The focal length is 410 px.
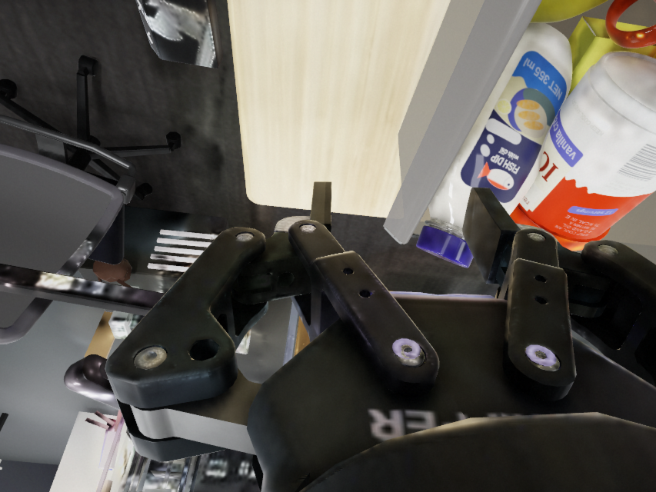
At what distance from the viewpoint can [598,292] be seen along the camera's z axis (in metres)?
0.12

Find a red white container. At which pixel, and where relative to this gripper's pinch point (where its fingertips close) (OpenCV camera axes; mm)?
(600, 121), offset (138, -58, 78)

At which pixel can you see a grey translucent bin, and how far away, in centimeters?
[470,35], 19.7 centimeters

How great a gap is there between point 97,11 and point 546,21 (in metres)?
1.50

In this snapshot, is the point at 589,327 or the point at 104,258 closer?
the point at 589,327

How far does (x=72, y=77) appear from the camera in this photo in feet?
4.92

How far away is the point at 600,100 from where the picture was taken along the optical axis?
0.25 m

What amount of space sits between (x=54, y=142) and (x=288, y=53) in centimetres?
127.8

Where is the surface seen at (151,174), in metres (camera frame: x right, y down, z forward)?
(-0.812, -0.328, 1.872)

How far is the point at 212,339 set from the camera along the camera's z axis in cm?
8.3

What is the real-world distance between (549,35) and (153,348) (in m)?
0.31

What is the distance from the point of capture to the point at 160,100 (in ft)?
5.10

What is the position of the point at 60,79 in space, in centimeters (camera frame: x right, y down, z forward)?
(-99.6, -61.9, 151.1)

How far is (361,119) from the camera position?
0.37 meters

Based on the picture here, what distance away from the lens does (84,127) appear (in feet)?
4.95

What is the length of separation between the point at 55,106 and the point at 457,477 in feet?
6.54

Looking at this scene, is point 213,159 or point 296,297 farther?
point 213,159

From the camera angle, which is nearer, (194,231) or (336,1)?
(336,1)

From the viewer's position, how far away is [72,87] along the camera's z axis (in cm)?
153.4
